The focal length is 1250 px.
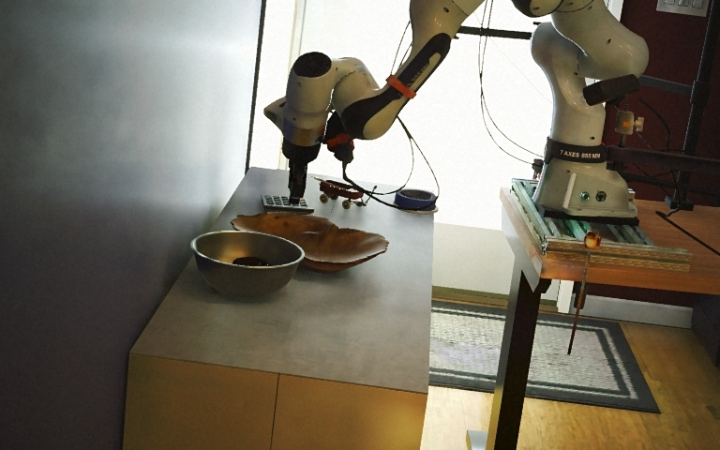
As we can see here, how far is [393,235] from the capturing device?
8.461 feet

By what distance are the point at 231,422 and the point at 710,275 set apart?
1108 millimetres

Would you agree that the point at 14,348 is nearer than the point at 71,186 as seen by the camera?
Yes

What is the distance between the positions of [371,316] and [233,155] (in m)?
1.003

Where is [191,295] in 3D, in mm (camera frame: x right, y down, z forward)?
(-284, 119, 2105)

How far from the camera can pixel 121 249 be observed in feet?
5.625

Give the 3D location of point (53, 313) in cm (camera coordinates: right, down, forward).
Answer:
(-33.5, 9.7, 136.7)

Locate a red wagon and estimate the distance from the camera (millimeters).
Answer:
(357, 197), 2718 millimeters

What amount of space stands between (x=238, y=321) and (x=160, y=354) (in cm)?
19.8

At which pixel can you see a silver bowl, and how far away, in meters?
[281,253], 2.209 meters

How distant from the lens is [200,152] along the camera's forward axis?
2.394 meters

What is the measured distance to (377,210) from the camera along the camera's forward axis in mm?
2749

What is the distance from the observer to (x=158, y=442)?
74.30 inches

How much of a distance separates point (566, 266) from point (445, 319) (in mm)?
1872

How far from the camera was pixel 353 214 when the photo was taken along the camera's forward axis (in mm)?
2698

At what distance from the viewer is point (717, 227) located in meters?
2.868

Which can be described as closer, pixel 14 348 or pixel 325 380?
pixel 14 348

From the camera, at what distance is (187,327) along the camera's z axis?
1967 millimetres

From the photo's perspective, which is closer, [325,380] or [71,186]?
[71,186]
